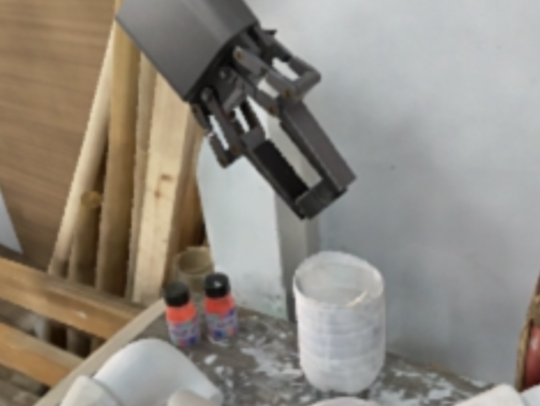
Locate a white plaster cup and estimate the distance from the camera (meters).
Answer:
(335,333), 0.735 meters

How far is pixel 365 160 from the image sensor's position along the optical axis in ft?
3.596

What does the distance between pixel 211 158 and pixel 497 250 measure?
1.493 ft

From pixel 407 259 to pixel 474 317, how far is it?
0.146 m

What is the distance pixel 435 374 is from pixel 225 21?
0.513 m

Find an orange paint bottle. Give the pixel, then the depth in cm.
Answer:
(178, 331), 87.6 cm

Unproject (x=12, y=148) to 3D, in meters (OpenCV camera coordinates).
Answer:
(-0.654, -0.136, 1.731)

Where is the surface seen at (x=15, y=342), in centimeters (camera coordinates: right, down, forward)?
(-56.4, 30.7, 146.1)

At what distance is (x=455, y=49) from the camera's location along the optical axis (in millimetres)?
967

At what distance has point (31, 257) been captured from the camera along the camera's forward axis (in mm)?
1974

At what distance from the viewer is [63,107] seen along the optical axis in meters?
1.497

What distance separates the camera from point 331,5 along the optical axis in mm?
1007

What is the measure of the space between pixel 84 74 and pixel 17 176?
522 mm

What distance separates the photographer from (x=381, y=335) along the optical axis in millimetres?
767

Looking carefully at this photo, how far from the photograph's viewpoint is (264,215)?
1.072 metres

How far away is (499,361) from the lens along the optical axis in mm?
1181
